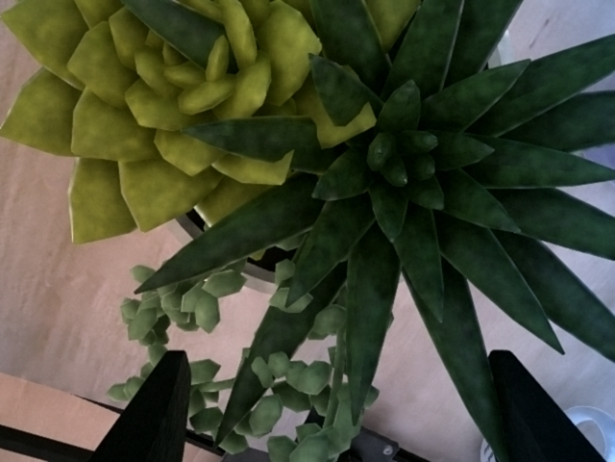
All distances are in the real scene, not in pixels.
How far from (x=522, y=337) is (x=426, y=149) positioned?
398 millimetres

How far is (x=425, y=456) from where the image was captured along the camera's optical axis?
0.489m

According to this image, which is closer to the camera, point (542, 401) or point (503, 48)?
point (542, 401)

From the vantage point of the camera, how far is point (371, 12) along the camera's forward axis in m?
0.096

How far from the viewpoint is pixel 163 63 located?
0.093m

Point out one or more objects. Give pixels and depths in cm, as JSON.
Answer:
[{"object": "green succulent plant", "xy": [414, 100], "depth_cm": 8.5}]

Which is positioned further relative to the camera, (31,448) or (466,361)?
(31,448)

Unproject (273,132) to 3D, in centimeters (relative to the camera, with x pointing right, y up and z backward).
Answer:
(-0.6, 1.7, -8.9)

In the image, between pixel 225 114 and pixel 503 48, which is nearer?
pixel 225 114

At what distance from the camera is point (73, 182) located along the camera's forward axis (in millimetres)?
106

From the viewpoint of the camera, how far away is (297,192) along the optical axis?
10.4cm

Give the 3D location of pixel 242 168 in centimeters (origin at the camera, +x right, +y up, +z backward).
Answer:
(-1.2, 1.1, -9.6)

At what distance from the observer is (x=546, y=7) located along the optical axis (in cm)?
34.3

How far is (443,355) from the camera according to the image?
10.3 centimetres

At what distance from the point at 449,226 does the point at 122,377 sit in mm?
220

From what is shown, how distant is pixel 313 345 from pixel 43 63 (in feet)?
0.646

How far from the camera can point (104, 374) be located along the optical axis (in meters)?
0.267

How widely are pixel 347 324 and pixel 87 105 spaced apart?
0.062m
